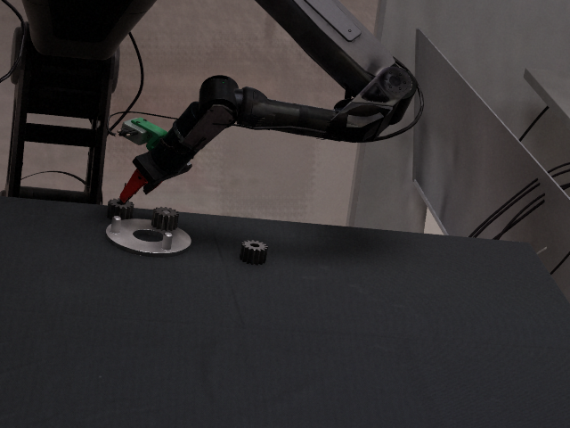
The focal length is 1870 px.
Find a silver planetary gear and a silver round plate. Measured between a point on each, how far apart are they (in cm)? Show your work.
Silver planetary gear: pixel (158, 214), depth ≈ 301.9 cm
Silver round plate: pixel (118, 227), depth ≈ 297.4 cm
Gap across the image ≈ 6.4 cm
Depth gap = 301.9 − 297.4 = 4.5 cm
Total distance = √(gap across the image² + depth gap²) = √(6.4² + 4.5²) = 7.8 cm
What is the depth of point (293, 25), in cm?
302.6
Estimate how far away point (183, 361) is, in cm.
260.3
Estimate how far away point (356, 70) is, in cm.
296.7
